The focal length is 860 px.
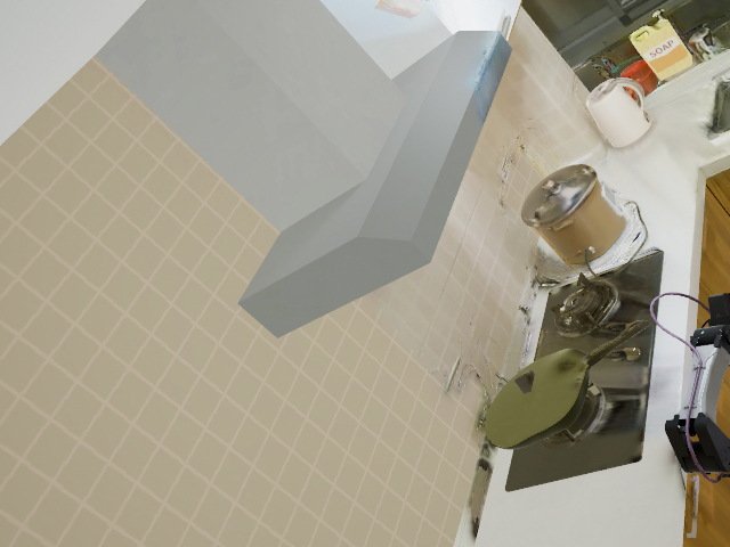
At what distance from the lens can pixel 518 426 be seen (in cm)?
232.1

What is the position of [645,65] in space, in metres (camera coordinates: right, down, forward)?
(1.097, -0.816, 3.364)

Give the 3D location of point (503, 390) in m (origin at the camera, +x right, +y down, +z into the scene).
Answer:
(0.406, 0.342, 2.513)

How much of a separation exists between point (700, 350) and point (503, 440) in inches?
28.07

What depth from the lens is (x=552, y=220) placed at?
285.2 cm

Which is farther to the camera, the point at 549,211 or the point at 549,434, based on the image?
the point at 549,211

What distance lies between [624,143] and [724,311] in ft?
5.267

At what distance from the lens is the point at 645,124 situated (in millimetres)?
3258

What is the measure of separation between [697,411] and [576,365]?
26.14 inches

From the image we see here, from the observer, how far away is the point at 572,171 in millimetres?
2946

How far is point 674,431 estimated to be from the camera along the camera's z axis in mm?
1689

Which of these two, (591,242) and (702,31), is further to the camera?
(702,31)

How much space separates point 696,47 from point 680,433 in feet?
6.614

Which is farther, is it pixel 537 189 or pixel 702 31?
pixel 702 31

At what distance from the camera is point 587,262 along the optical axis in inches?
111.97

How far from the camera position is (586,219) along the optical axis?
2.847 m

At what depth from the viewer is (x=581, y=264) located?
2.962m
